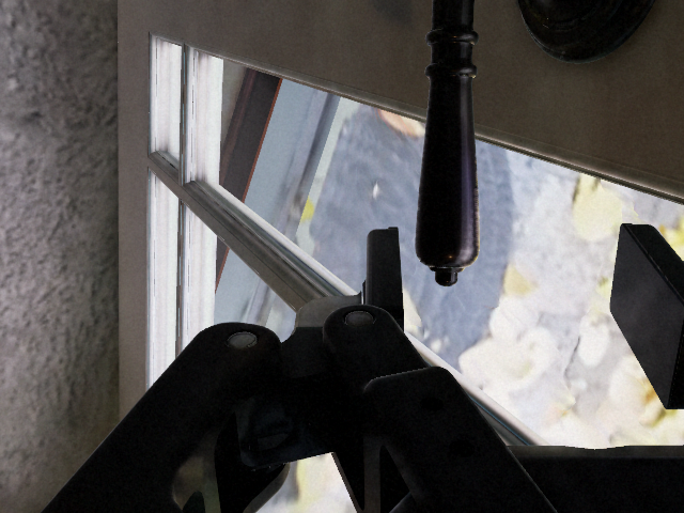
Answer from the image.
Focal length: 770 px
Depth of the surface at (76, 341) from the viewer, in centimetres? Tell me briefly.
About 115.5 centimetres from the camera.
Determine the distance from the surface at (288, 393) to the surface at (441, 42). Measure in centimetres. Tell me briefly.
Around 15.2 centimetres, point to point.
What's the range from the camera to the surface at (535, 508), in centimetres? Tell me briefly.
Depth: 8.0 centimetres.
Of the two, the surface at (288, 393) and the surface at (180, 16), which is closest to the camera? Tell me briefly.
the surface at (288, 393)
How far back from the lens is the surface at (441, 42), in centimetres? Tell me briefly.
23.7 centimetres, roughly.
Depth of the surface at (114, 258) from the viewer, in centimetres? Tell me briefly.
Approximately 114.1 centimetres.
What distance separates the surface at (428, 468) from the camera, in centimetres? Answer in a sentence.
Its depth is about 8.6 centimetres.
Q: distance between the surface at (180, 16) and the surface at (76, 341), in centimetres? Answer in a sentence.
That's roughly 59.9 centimetres.
